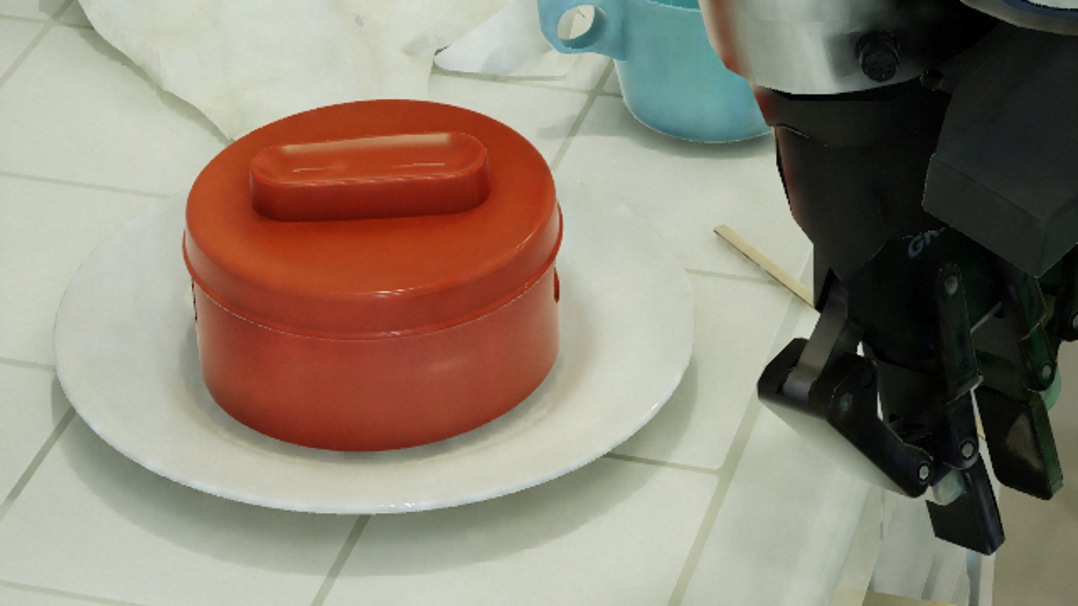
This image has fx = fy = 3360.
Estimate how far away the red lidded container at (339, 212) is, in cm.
107.1
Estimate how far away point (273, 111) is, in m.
1.241
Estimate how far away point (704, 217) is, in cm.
119.8
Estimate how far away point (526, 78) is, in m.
1.284
